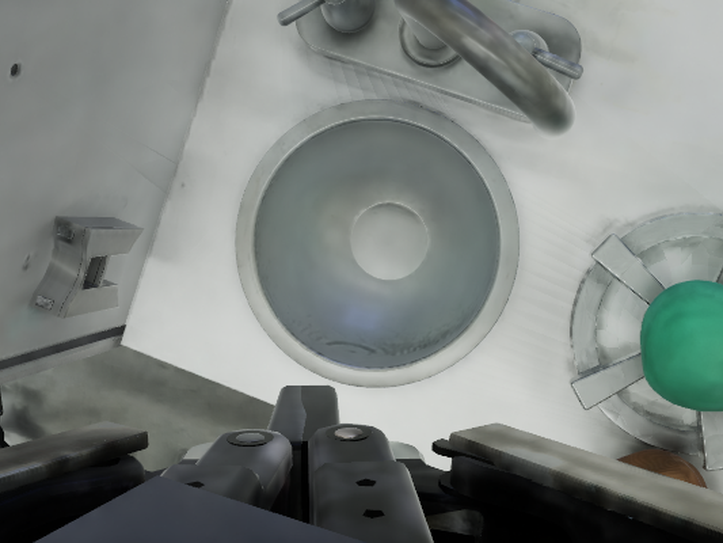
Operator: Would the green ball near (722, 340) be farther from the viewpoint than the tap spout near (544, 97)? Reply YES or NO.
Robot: YES
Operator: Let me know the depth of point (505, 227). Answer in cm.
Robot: 57.8 cm from the camera.
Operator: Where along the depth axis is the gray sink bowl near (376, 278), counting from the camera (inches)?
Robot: Close to 25.9 in.
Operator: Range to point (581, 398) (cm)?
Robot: 55.4 cm or so.
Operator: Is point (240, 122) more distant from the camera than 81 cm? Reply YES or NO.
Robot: NO
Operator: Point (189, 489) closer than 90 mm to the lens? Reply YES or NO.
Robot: YES
